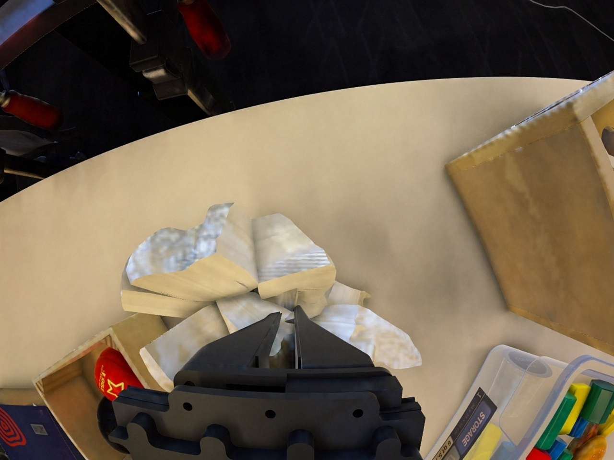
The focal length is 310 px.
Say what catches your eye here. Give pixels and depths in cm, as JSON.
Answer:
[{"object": "dark green block", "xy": [604, 391], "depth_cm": 18.8}]

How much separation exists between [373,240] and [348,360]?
153 millimetres

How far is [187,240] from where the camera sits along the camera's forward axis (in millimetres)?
141

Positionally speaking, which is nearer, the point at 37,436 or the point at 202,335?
the point at 202,335

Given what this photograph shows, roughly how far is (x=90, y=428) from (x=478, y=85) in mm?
474

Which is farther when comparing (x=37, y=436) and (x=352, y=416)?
(x=37, y=436)

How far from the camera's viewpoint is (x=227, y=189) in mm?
234

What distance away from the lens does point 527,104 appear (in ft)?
0.740

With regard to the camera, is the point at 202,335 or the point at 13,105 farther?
the point at 13,105

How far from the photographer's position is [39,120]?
235 mm

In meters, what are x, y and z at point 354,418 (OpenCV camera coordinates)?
(0.011, 0.043, 0.063)

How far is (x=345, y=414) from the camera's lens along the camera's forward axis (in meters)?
0.063

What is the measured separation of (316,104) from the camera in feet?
0.761

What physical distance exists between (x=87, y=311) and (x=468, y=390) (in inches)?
14.07

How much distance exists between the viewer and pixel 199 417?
0.063 metres

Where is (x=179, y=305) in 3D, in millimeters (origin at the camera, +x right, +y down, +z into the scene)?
(-61, 36, 138)

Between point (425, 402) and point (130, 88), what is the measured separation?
131.1 cm

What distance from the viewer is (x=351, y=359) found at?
8.5cm
